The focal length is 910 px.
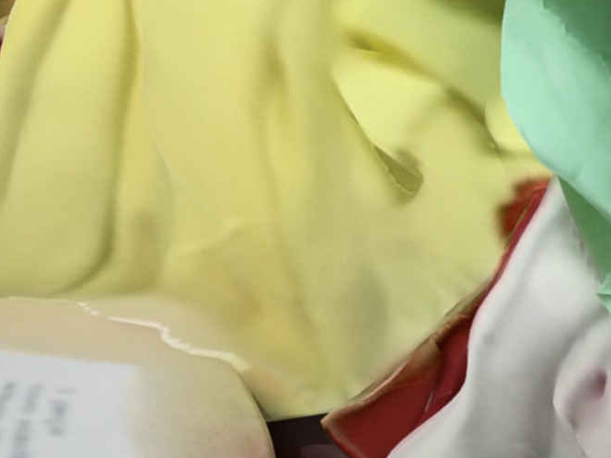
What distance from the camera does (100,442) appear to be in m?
0.228

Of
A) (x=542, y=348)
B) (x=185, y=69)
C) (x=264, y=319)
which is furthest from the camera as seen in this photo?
(x=264, y=319)

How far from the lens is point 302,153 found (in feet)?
0.762

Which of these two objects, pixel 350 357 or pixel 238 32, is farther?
pixel 350 357

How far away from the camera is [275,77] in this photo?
229mm

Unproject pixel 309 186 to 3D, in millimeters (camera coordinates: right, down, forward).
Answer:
(1, -11, 236)

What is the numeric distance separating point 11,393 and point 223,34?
10.4 cm

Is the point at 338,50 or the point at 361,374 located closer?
the point at 338,50

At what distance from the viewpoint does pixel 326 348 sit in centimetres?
25.6

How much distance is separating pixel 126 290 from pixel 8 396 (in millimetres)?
51

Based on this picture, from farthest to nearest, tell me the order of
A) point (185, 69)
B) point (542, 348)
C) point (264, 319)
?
point (264, 319) → point (185, 69) → point (542, 348)

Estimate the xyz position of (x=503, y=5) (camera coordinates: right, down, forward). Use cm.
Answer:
(5.0, -5.6, 22.6)

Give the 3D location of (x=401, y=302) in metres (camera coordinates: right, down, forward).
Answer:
(0.026, 0.019, 0.240)

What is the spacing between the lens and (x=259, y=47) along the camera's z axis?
22.7 cm

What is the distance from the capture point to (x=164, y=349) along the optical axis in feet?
0.828

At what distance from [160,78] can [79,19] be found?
0.036 m

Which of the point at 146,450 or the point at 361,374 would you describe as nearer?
the point at 146,450

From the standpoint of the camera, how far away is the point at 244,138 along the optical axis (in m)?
0.234

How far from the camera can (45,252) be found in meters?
0.274

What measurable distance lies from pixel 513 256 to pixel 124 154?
11.8 centimetres

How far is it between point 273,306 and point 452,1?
96 millimetres

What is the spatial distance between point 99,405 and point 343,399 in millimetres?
68

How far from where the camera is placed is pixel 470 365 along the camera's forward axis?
0.215 meters
